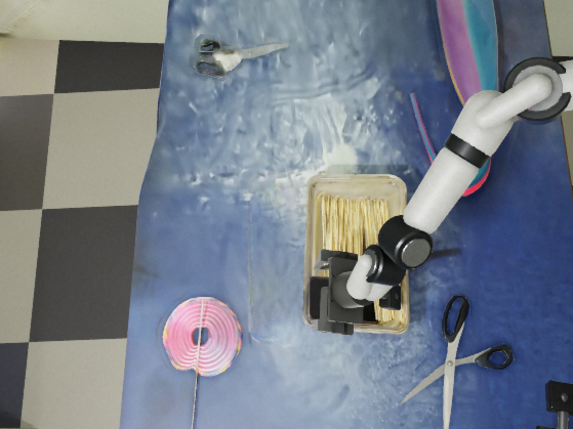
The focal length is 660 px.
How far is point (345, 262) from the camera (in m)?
1.089
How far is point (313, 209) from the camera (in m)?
1.248
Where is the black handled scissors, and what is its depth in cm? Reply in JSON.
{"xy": [449, 379], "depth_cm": 120.1}
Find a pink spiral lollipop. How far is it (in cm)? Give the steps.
Location: (181, 344)
Edge pixels: (163, 342), (218, 374)
Size in pixels = √((218 − 163)² + (374 − 342)²) = 64 px
Actual size ≈ 12.2 cm
Depth = focal length × actual size / size in pixels = 660 × 12.2 / 64 = 125.8 cm
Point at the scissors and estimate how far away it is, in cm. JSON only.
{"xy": [224, 63], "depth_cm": 145.6}
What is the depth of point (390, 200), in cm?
131.6
